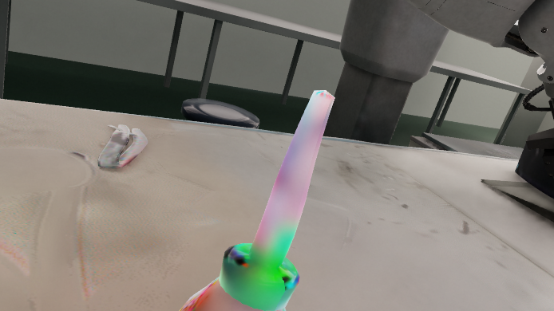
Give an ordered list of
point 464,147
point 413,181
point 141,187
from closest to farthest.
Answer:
point 141,187 < point 413,181 < point 464,147

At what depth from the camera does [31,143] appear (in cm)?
39.4

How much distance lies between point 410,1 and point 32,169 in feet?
1.287

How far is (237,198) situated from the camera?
405mm

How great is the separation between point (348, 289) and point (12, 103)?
1.297 ft

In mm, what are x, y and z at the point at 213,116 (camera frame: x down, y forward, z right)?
(-139, 1572, -228)

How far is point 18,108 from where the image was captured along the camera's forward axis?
456 mm

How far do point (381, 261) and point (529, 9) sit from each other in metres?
0.309

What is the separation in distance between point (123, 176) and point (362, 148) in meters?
0.398

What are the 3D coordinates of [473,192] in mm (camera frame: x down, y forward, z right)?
(53, 626, 282)

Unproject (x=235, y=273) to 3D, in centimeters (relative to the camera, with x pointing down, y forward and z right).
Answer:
(4.1, 15.0, -1.4)

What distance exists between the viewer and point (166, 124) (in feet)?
1.755

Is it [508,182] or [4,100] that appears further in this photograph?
[508,182]

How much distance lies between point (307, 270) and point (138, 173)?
0.178m

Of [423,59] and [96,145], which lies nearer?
[96,145]

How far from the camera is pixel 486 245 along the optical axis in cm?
46.3

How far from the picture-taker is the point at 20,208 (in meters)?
0.300

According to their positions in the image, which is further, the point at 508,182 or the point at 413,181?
the point at 508,182

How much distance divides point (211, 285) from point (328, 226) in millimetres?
249

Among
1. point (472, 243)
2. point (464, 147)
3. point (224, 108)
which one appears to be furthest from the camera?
point (224, 108)

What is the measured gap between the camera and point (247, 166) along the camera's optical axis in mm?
484

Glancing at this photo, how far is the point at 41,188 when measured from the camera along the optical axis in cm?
33.0

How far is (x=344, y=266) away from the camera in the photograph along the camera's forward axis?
1.134 ft
